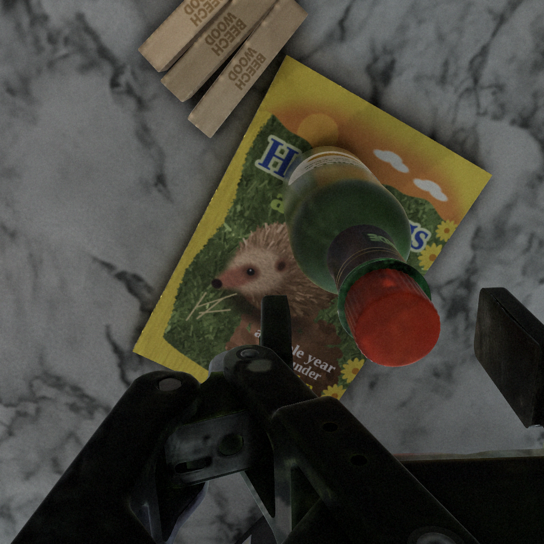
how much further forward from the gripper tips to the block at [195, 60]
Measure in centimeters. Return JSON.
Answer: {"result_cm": 14.5}
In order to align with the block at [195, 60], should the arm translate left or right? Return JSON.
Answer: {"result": "left"}
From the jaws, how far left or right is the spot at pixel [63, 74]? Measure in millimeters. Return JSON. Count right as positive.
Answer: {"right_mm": -136}
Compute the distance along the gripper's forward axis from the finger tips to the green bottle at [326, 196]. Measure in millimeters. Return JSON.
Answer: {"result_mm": 61}
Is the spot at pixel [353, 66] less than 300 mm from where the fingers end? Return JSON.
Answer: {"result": true}
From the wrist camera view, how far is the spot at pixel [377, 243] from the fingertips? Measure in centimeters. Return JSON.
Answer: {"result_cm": 2.9}
